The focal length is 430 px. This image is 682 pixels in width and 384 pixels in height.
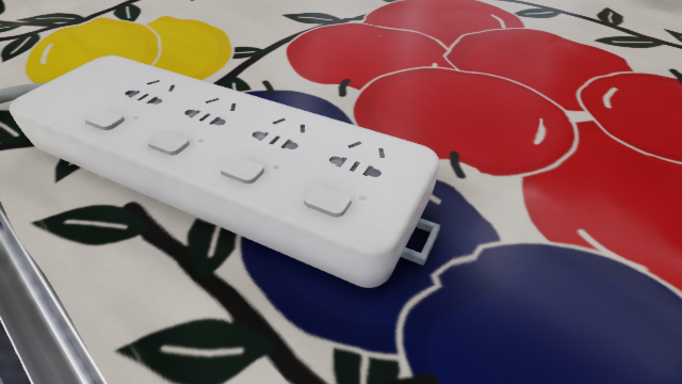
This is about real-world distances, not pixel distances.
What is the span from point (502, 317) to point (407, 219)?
53mm

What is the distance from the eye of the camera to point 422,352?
0.512ft

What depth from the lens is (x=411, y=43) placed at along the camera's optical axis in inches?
13.58

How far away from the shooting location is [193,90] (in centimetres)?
23.5

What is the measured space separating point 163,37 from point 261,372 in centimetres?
29.9

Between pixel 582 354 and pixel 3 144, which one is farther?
pixel 3 144

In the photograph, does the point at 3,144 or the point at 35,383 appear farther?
the point at 3,144

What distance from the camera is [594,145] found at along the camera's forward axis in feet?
0.804

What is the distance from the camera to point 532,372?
0.151m

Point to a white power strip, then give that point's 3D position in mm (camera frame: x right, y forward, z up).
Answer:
(231, 176), at (-46, 181, 7)

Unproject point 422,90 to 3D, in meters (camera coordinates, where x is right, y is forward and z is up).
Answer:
(0.056, 0.291, 0.069)

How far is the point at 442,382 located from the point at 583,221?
0.110 meters

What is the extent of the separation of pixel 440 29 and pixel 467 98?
0.367ft

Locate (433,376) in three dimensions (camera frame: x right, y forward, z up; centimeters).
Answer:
(3.2, 15.0, -6.4)

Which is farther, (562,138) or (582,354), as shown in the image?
(562,138)

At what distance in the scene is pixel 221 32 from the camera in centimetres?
35.8

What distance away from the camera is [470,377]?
0.150m

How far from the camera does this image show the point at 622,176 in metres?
0.225
